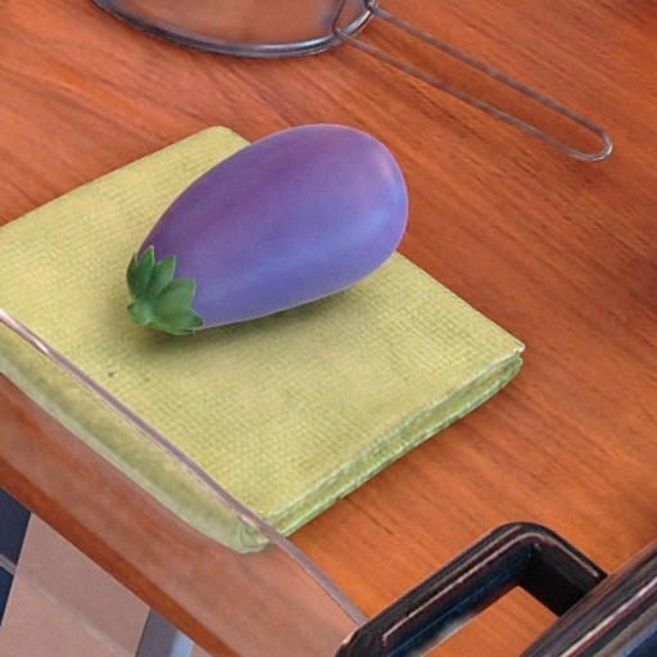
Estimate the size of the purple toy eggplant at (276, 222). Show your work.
Real size ≈ 7.0 cm
Opposite edges: (125, 273), (404, 180)
Size in the image = √((404 − 125)² + (273 − 180)²) = 294 px
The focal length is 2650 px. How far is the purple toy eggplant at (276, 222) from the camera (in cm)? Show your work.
Distance from the camera = focal length × real size / size in the image = 2650 × 7.0 / 294 = 63.1 cm
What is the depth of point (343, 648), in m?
0.503
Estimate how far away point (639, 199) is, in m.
0.707
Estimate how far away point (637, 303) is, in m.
0.673
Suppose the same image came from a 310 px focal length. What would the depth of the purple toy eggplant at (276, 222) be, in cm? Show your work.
Distance from the camera = focal length × real size / size in the image = 310 × 7.0 / 294 = 7.4 cm
